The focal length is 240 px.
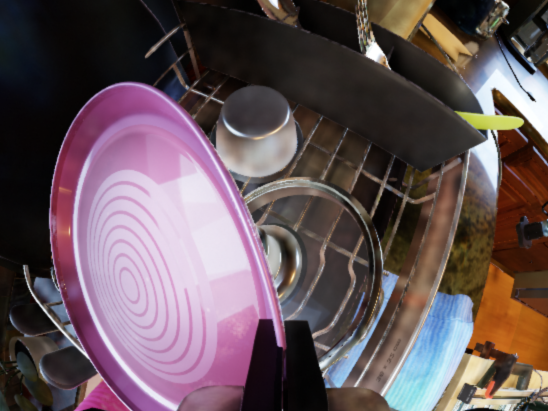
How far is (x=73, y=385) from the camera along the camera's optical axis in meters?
0.102

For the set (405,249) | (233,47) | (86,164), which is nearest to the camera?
(86,164)

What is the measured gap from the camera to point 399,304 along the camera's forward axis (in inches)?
6.77

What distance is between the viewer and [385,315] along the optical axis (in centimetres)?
19.2

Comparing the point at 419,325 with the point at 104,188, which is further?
the point at 419,325

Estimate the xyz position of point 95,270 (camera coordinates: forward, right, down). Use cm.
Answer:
(12.3, -11.5, 4.1)

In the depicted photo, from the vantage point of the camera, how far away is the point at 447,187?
0.192m

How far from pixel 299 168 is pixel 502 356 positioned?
55.1cm

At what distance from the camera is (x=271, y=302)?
0.159 feet

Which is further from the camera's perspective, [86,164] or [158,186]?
[86,164]

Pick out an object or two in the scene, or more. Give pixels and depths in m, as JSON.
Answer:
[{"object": "small plant", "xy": [42, 342], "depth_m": 0.185}, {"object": "small metal bowl", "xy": [247, 115], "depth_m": 0.186}, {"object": "utensil holder", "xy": [393, 108], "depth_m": 0.180}, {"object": "metal spoon", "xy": [280, 3], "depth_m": 0.166}, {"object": "purple plate", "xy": [173, 267], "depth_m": 0.087}]

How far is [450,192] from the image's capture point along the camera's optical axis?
18.3 cm

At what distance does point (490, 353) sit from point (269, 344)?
593 millimetres

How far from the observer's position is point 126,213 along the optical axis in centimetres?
10.0

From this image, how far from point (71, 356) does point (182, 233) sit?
0.618ft

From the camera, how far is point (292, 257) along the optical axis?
0.466ft

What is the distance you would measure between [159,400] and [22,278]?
12.12 inches

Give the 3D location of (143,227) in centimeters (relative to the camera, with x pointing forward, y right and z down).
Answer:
(9.4, -5.6, 0.9)
